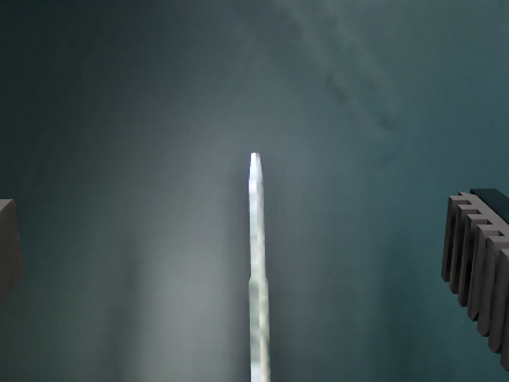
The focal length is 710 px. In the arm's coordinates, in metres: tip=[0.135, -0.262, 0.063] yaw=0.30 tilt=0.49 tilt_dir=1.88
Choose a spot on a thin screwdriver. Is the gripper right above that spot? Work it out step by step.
Thin screwdriver: at (263, 329)
Going straight down, the gripper lands at: (239, 282)
Offset right in the image ≈ 0.006 m
Offset up in the image ≈ -0.012 m
Image right, in the arm's axes = (cos(yaw), sin(yaw)) = (cos(0.30), sin(0.30)) = (0.955, 0.296)
Image up, in the arm's axes = (-sin(yaw), cos(yaw)) = (-0.296, 0.955)
Move = offset right · image right + offset up · image up = 0.006 · (0.955, 0.296) + (-0.012) · (-0.296, 0.955) = (0.009, -0.010) m
Goal = tip + move = (0.135, -0.262) + (0.009, -0.010) = (0.144, -0.272) m
Length of the move = √(0.009² + (-0.010)²) = 0.013 m
Lined up (within 0.02 m)? 0.013 < 0.02, so yes
